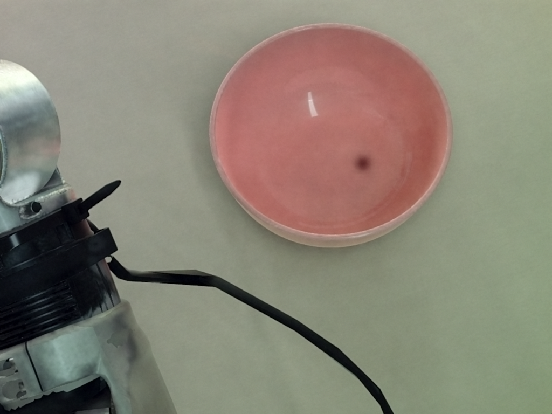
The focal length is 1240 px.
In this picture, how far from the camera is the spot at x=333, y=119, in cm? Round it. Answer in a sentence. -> The distance between the lens and the spot at x=333, y=119 is 73 cm.
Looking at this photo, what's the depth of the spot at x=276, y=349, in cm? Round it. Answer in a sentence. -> From the viewpoint of this photo, the spot at x=276, y=349 is 68 cm away.
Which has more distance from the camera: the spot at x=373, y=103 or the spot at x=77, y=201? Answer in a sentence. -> Between the spot at x=77, y=201 and the spot at x=373, y=103, the one lying at greater depth is the spot at x=373, y=103.
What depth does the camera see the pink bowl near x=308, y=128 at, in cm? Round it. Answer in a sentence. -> The picture puts the pink bowl near x=308, y=128 at a depth of 73 cm.
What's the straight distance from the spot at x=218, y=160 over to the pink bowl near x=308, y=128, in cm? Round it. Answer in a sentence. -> The spot at x=218, y=160 and the pink bowl near x=308, y=128 sit about 9 cm from each other.
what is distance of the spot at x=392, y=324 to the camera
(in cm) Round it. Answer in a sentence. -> Along the camera's viewing axis, the spot at x=392, y=324 is 69 cm out.
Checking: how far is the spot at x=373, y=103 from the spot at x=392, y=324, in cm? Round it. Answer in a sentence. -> The real-world distance between the spot at x=373, y=103 and the spot at x=392, y=324 is approximately 13 cm.
